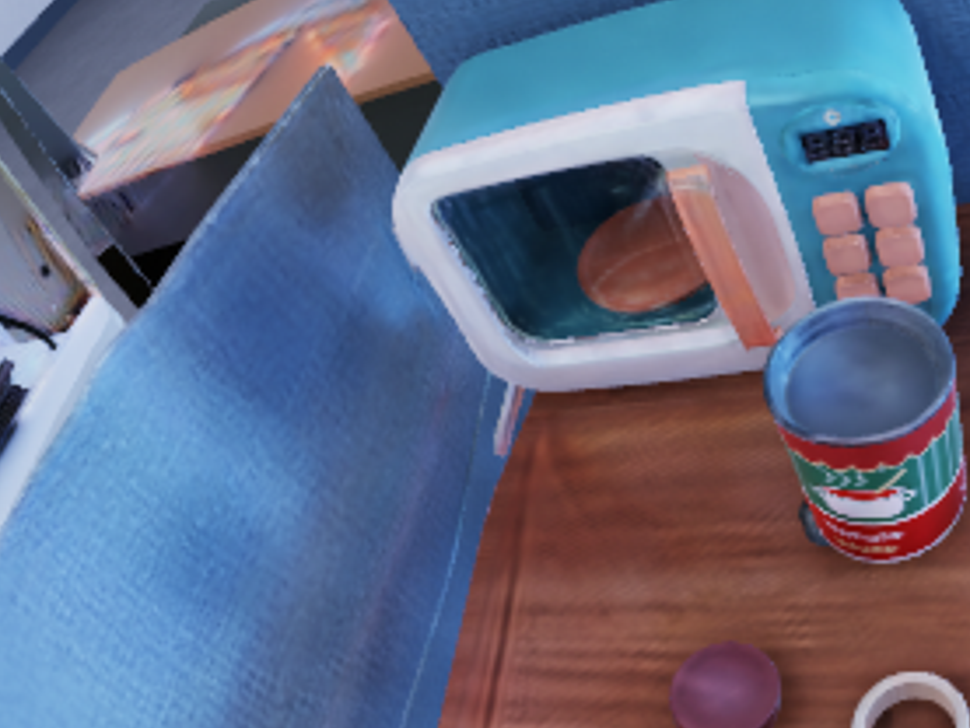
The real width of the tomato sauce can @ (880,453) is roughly 63 millimetres.
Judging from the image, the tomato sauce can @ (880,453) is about 103 millimetres long.
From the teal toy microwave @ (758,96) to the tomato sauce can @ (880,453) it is 132 millimetres.
